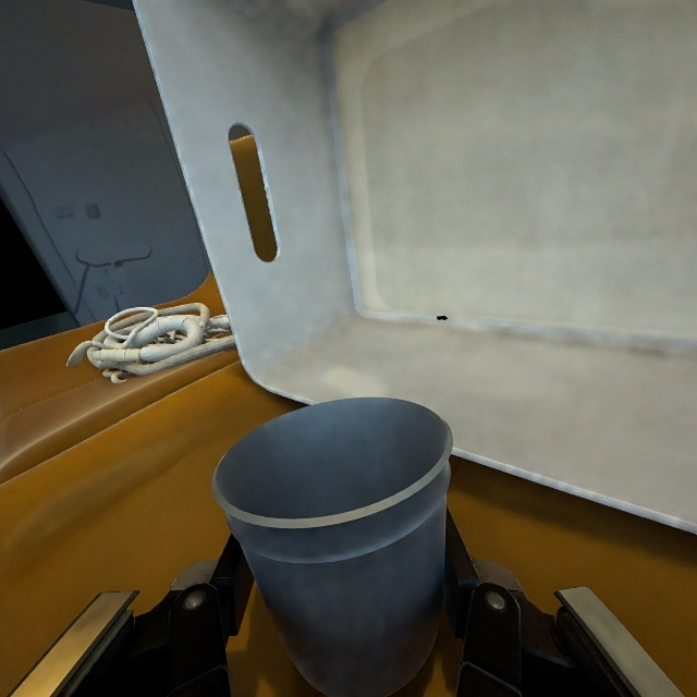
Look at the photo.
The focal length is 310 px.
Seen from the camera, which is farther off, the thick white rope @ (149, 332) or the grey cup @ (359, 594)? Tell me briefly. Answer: The farther one is the thick white rope.
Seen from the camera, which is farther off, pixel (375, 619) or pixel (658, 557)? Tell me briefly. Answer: The farther one is pixel (658, 557).
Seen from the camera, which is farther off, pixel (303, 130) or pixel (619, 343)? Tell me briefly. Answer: The farther one is pixel (303, 130).
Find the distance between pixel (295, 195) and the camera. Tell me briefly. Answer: 276 mm from the camera.
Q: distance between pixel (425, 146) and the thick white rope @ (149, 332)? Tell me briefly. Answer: I'd say 401 mm.
